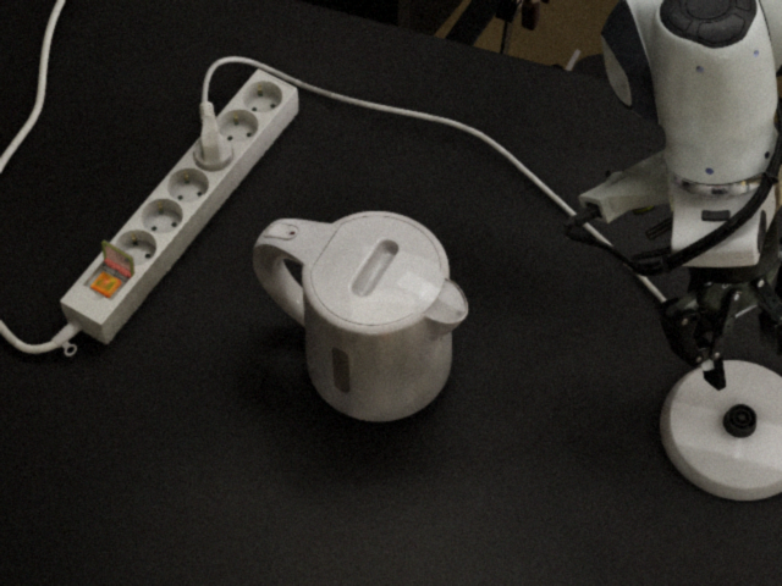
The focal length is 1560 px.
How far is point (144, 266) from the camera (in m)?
1.45
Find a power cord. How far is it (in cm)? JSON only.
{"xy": [205, 82], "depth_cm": 153.6}
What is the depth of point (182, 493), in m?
1.37
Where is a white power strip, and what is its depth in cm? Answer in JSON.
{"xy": [150, 248], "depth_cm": 147.8}
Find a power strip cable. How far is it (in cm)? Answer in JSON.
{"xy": [36, 115], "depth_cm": 157.7}
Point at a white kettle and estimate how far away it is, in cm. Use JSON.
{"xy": [365, 369], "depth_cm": 132.4}
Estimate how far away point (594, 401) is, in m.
1.42
